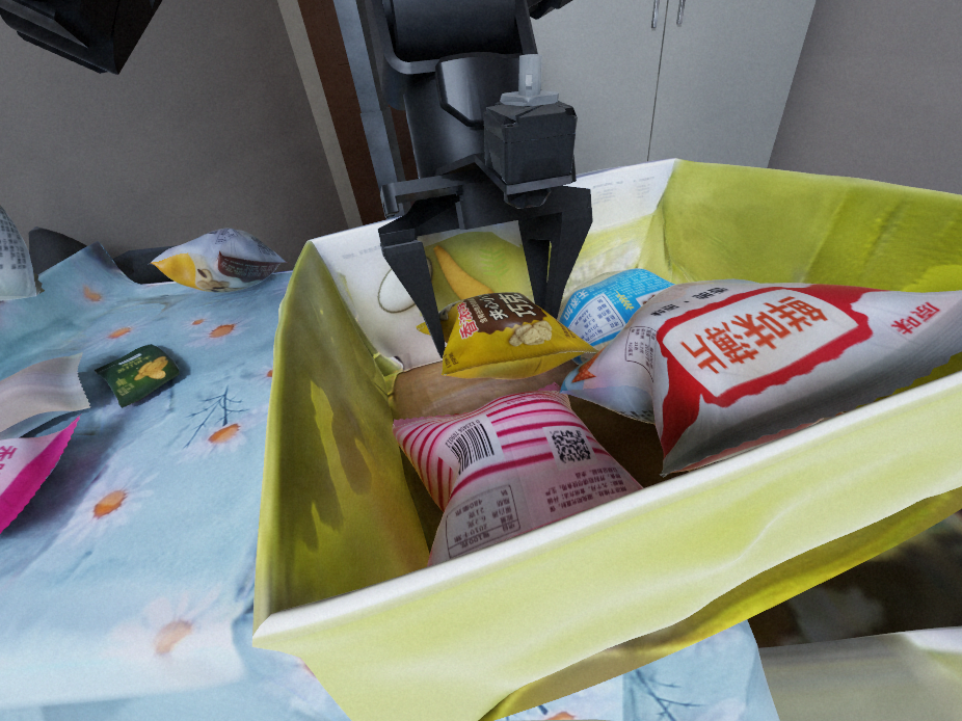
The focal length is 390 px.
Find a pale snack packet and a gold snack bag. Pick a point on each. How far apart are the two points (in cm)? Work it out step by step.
Pale snack packet: at (44, 385), depth ~ 32.3 cm
Gold snack bag: at (479, 326), depth ~ 22.5 cm
Gap in the image plane ~ 36.2 cm
Depth gap = 32.3 - 22.5 = 9.8 cm
Distance = sqrt(gap in the image plane**2 + depth gap**2) = sqrt(36.2**2 + 9.8**2) = 37.5 cm
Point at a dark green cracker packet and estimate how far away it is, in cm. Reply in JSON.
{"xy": [135, 378], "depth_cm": 36.0}
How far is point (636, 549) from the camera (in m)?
0.091
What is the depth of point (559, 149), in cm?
12.9
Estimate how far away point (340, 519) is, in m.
0.118
